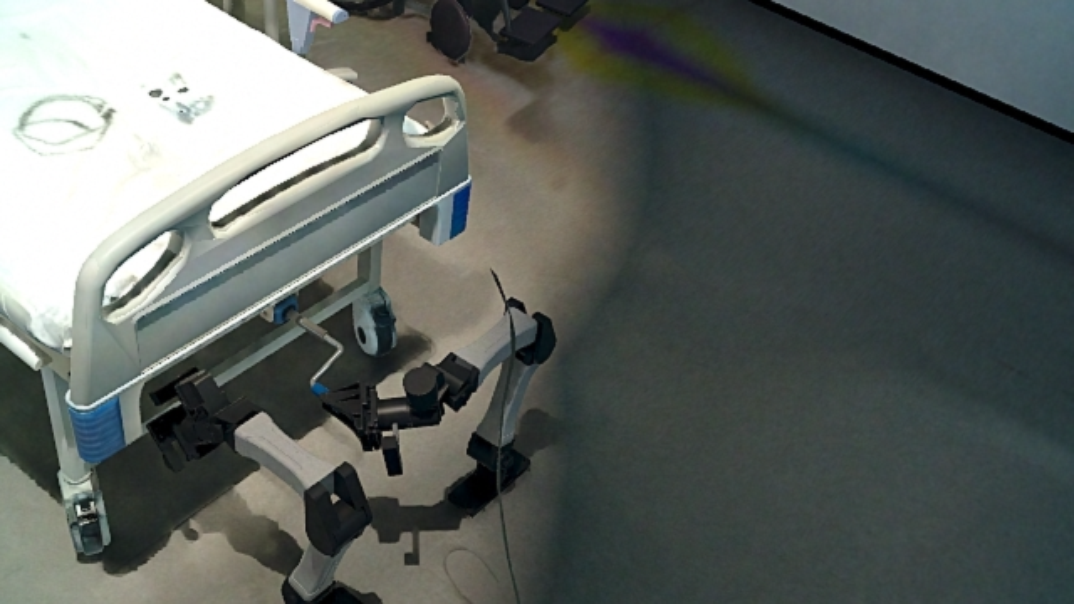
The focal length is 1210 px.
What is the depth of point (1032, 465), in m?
2.79
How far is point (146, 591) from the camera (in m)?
2.25
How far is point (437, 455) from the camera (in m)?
2.59
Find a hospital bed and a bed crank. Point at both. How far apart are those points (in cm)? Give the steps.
Hospital bed: at (309, 232), depth ~ 211.1 cm
Bed crank: at (316, 378), depth ~ 216.1 cm
Offset across the image ~ 25.8 cm
Depth offset = 216.1 - 211.1 = 5.0 cm
Straight-line distance = sqrt(offset across the image**2 + depth offset**2) = sqrt(25.8**2 + 5.0**2) = 26.3 cm
